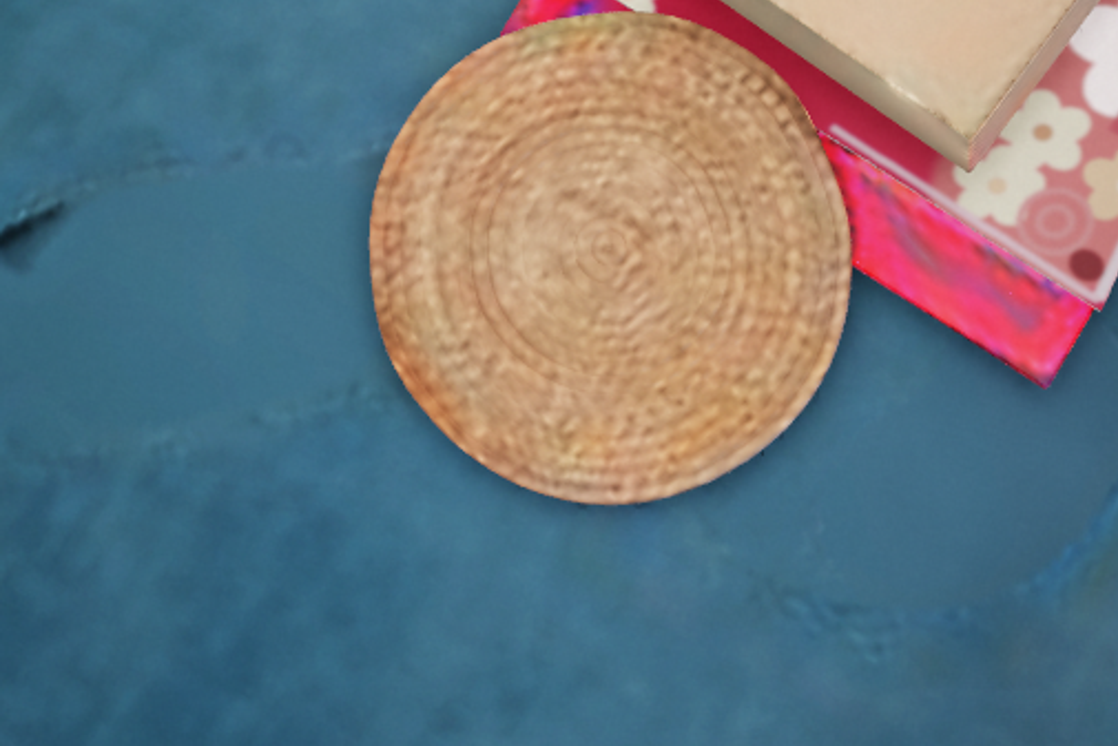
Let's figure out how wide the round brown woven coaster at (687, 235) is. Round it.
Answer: 15cm wide.
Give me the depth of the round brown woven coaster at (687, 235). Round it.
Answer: It's 77cm away.
